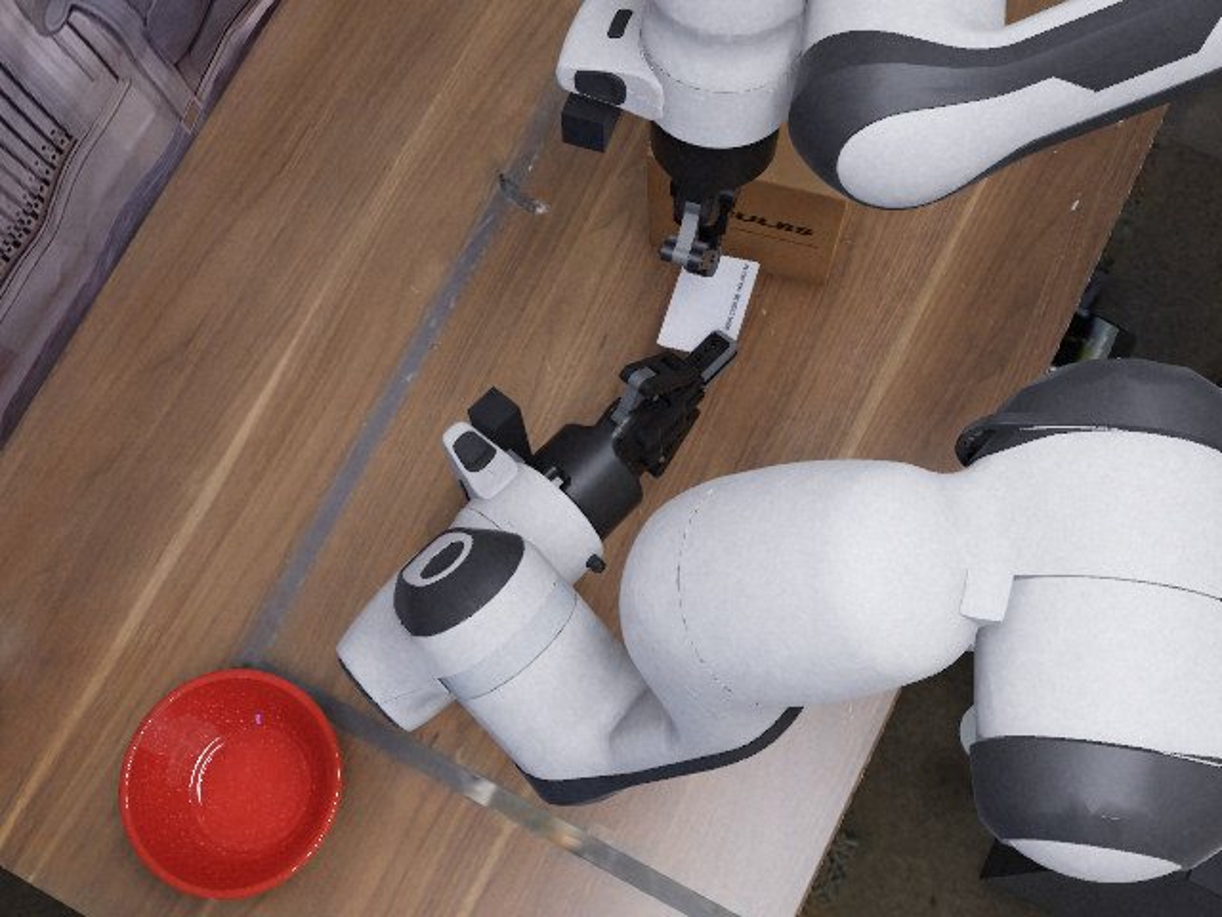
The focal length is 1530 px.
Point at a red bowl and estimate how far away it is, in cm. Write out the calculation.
Pixel: (254, 746)
Edges: (230, 668), (230, 899)
Apparent span = 899 − 668 = 231 px
Actual span ≈ 16.6 cm
Depth = focal length × actual span ÷ apparent span = 1530 × 16.6 ÷ 231 = 109.9 cm
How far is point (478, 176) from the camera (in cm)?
130.5
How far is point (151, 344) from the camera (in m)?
1.280
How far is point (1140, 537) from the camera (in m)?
0.601
